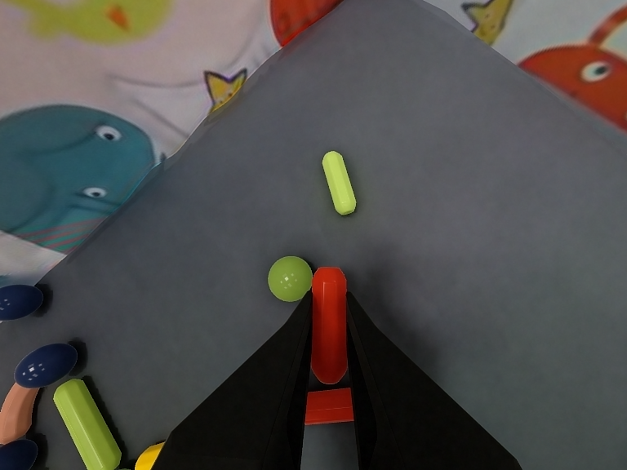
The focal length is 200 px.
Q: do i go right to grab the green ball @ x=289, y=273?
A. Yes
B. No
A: B. No
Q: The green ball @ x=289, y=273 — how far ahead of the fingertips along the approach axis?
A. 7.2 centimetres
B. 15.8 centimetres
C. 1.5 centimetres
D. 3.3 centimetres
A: D. 3.3 centimetres
